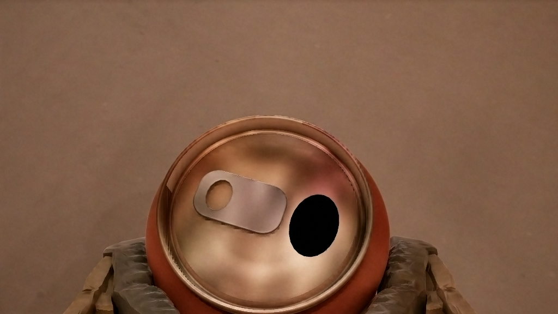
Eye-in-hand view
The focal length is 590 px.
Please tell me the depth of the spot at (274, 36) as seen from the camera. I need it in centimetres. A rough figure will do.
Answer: 34 cm
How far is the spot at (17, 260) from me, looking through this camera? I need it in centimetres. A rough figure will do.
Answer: 28 cm
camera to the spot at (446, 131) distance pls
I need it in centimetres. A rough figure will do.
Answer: 31 cm
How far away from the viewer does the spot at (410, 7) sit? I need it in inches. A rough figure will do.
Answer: 14 in
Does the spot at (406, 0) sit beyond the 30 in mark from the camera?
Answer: no
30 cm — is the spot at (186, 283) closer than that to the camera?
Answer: yes
